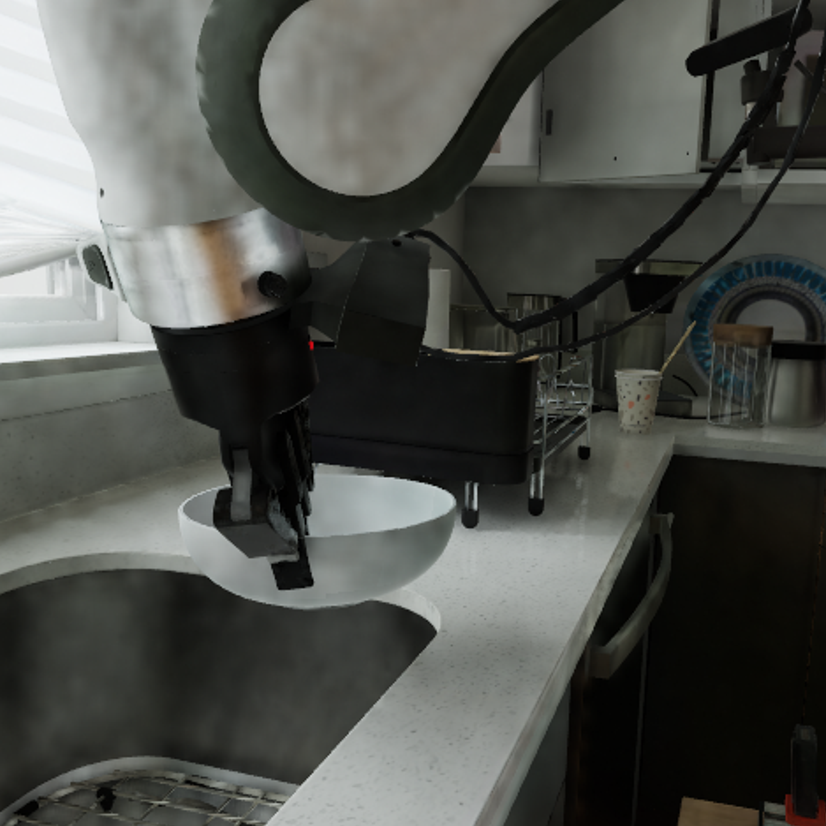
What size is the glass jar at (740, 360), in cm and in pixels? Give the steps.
Real size ≈ 20.7 cm
Opposite edges: (735, 429), (743, 324)
Size in pixels = √((743 - 735)² + (429 - 324)²) = 105 px
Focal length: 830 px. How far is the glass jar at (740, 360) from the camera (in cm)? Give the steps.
Depth = focal length · real size / size in pixels = 830 · 20.7 / 105 = 163.6 cm
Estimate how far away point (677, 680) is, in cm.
168.2
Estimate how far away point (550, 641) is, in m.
0.64
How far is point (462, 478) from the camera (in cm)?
90.5
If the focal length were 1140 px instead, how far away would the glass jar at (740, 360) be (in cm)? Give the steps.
Depth = focal length · real size / size in pixels = 1140 · 20.7 / 105 = 224.7 cm
